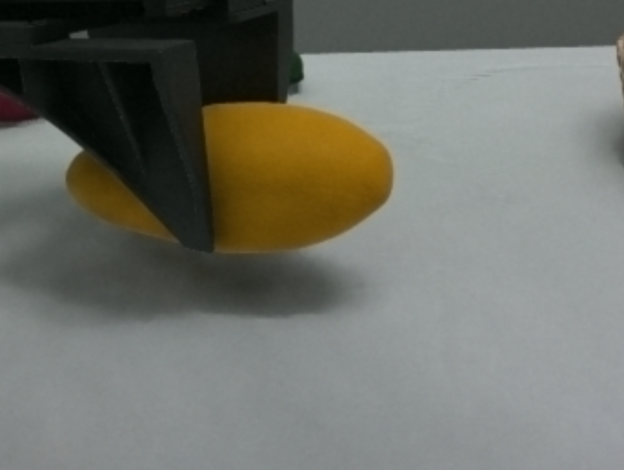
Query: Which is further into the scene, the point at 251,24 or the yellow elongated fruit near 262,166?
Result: point at 251,24
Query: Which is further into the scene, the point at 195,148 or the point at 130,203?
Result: point at 130,203
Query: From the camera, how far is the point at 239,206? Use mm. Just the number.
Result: 227
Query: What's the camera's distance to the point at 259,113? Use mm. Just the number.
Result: 232
